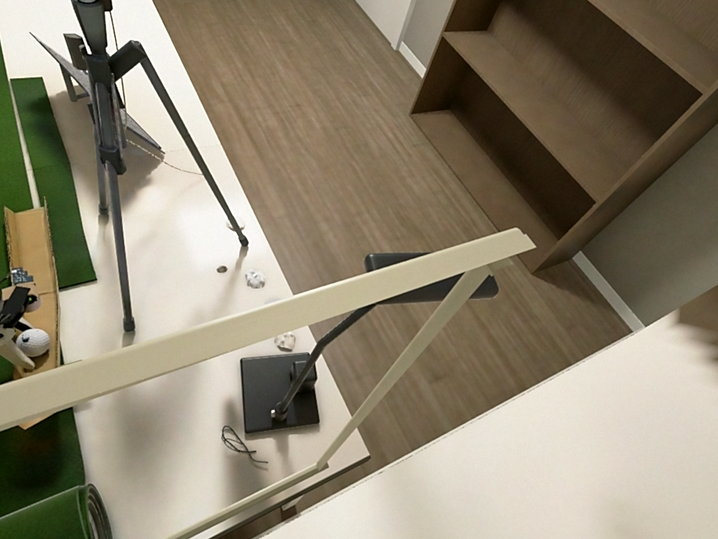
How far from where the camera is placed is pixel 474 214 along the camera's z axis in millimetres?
2307

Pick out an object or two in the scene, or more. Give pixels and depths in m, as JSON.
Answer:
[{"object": "white golf ball", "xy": [29, 342], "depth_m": 0.676}, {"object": "black tripod", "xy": [84, 1], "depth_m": 0.470}, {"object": "small green turf mat", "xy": [37, 143], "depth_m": 0.974}, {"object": "thin gray panel", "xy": [63, 62], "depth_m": 0.947}]

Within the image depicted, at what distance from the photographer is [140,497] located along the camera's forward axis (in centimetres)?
66.2

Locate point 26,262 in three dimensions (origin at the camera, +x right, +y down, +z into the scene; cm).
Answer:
(-60.9, -1.2, 81.4)

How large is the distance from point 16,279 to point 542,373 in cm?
180.1

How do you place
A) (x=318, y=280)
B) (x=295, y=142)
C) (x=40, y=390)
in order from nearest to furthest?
(x=40, y=390), (x=318, y=280), (x=295, y=142)

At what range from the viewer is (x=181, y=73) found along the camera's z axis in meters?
1.235

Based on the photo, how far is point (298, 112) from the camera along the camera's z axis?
95.55 inches

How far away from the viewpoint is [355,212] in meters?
2.109

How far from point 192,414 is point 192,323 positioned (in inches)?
6.75

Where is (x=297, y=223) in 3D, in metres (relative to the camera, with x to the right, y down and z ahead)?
(-0.275, -0.204, 1.983)

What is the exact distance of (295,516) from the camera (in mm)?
1284

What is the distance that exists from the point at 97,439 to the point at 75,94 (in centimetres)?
82.8

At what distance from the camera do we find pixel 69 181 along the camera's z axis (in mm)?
940

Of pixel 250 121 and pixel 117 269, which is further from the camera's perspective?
pixel 250 121

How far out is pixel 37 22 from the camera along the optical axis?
121.0cm

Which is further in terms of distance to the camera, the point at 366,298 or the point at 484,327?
the point at 484,327

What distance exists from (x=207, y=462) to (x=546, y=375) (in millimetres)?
1541
